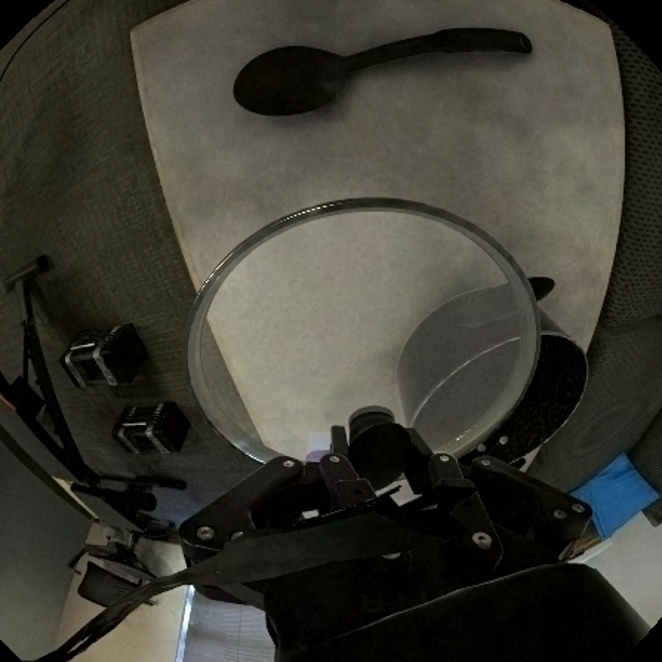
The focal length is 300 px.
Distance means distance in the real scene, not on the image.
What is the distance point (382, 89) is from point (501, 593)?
314 mm

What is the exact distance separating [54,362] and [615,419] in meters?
2.031

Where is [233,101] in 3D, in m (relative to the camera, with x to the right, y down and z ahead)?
(-0.087, -0.214, 0.211)

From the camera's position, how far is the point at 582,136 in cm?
20.5

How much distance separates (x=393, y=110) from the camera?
8.63 inches

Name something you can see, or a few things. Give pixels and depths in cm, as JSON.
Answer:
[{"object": "clear glass pot lid", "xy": [282, 331], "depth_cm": 13.8}, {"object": "blue cushion", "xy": [621, 483], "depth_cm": 57.7}, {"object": "dumbbell", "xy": [82, 366], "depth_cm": 78.4}, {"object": "black spoon", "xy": [282, 92], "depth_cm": 19.7}]

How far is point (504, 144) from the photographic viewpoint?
228mm

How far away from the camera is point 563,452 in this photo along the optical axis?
55.8cm

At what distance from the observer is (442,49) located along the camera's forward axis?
0.164 meters

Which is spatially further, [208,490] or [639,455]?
[208,490]

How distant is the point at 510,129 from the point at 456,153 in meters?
0.070

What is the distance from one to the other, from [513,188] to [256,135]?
0.856ft

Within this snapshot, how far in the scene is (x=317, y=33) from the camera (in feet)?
0.577

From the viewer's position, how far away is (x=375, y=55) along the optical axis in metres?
0.179

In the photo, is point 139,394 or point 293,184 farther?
point 139,394

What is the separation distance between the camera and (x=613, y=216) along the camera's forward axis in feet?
0.822

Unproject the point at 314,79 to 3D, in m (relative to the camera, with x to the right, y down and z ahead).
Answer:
(-0.012, -0.224, 0.201)
